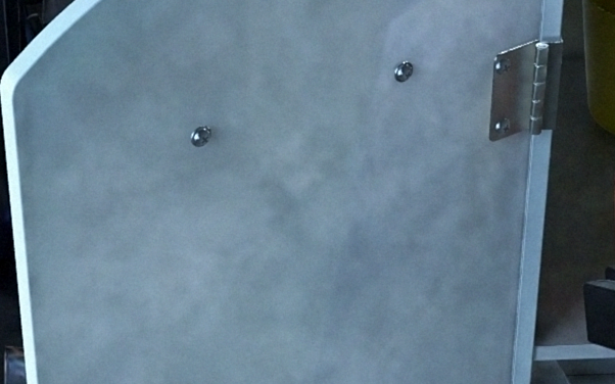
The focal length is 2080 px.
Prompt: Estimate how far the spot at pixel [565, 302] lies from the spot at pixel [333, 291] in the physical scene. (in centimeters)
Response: 16.8

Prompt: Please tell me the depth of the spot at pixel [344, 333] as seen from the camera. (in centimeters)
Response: 92.3

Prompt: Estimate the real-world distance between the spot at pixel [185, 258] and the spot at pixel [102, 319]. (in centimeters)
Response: 4.2

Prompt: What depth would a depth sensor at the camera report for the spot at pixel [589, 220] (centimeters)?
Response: 108.5

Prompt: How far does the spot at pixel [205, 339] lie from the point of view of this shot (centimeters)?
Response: 87.4

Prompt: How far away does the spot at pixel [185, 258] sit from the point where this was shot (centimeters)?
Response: 84.4

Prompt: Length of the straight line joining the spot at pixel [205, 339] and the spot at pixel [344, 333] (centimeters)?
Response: 7.7

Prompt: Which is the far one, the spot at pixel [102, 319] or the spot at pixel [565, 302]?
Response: spot at pixel [565, 302]

